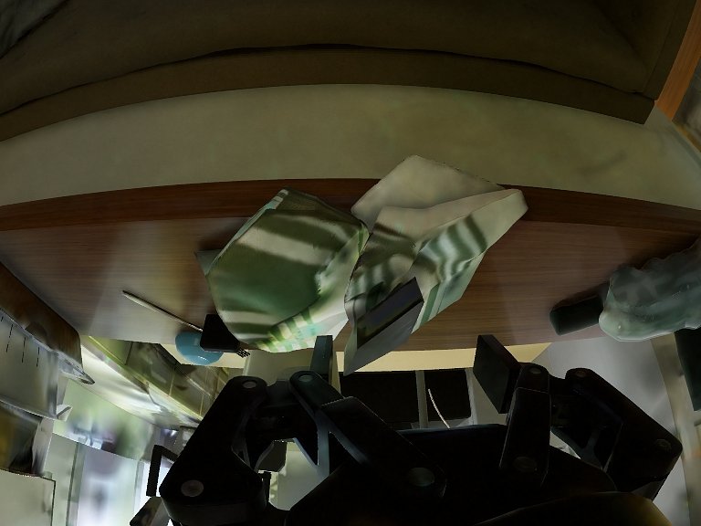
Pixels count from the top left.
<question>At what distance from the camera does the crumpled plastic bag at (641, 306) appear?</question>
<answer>27.6 cm</answer>
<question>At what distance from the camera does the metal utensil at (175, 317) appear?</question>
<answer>37.8 cm</answer>
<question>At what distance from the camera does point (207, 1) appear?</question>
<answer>40.4 cm</answer>
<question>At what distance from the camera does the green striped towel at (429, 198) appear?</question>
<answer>24.0 cm</answer>
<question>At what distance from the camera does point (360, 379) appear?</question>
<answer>126.7 cm</answer>
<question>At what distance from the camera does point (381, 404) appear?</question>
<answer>120.8 cm</answer>
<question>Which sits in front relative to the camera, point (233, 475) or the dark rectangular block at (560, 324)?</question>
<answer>point (233, 475)</answer>
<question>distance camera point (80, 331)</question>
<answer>43.9 cm</answer>
